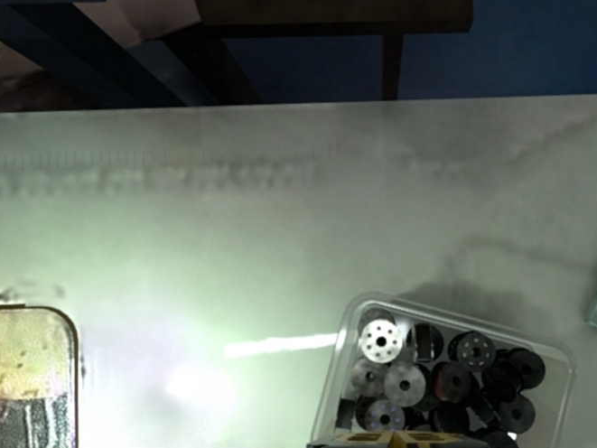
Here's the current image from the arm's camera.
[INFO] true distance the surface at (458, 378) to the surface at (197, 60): 658 millimetres
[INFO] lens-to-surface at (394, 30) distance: 522 millimetres
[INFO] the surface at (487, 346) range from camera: 170 millimetres
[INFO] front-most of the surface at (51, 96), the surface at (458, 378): the surface at (458, 378)
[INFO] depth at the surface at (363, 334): 178 millimetres
